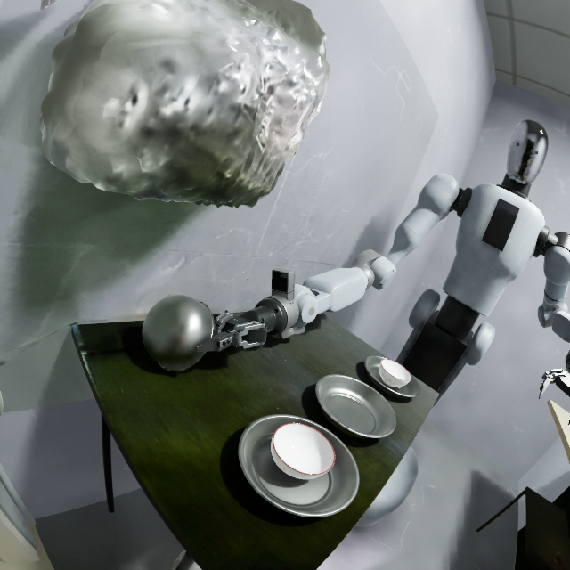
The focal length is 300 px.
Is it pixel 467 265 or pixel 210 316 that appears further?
pixel 467 265

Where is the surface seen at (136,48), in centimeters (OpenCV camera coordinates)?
(-13.5, -21.5, 18.4)

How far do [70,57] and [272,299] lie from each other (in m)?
0.490

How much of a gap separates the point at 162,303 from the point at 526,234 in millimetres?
898

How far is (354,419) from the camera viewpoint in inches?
19.05

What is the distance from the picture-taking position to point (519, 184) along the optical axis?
0.656 metres

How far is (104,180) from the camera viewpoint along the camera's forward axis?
264 millimetres

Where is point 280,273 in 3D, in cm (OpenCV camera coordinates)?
(-0.9, -2.1, 56.3)

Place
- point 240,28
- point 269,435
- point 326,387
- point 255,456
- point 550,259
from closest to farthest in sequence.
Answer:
point 240,28 → point 255,456 → point 269,435 → point 326,387 → point 550,259

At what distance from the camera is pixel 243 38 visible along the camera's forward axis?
0.245 metres

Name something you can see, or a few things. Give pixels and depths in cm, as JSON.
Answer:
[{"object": "white bowl", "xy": [314, 453], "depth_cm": 36.1}, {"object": "lumpy silver-grey mass", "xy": [166, 68], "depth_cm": 20.1}, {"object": "steel bowl", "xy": [193, 320], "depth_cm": 40.4}, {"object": "large steel plate", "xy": [360, 415], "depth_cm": 50.2}]

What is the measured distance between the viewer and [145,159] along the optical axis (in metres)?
0.242

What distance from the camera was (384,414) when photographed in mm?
506

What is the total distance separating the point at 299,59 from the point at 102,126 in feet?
0.859

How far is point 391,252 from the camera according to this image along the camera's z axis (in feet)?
2.861

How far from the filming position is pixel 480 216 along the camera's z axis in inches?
27.70

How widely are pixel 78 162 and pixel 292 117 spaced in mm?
257
